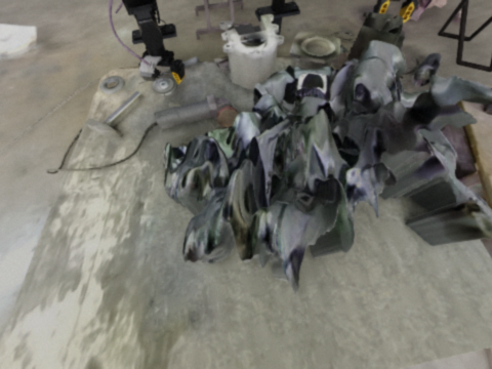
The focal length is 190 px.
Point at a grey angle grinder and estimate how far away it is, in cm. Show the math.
Pixel: (195, 109)
Endpoints: (157, 124), (230, 101)
Size in the image = √((230 − 157)² + (124 − 101)²) = 77 px
Actual size ≈ 26.0 cm
Distance = focal length × actual size / size in the image = 190 × 26.0 / 77 = 64.2 cm
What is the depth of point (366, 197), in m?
0.32
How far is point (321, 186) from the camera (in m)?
0.32
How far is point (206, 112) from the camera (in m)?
0.66
